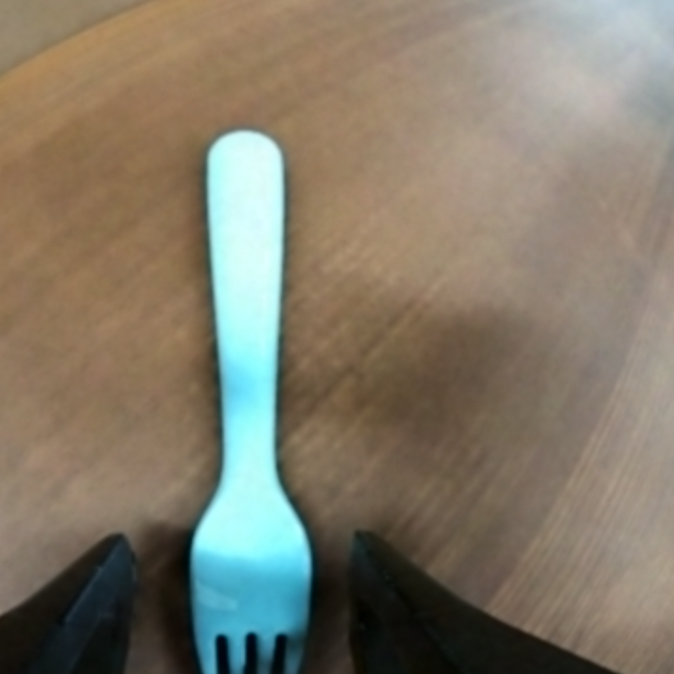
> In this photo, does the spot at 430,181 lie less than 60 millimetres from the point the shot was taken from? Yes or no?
No.
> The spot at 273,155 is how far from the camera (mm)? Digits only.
132
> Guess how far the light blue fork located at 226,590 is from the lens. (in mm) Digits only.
84
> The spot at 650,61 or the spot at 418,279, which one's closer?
spot at 418,279
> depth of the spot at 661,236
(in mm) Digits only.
174
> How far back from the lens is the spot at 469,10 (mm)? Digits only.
216
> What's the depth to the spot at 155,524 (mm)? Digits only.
96
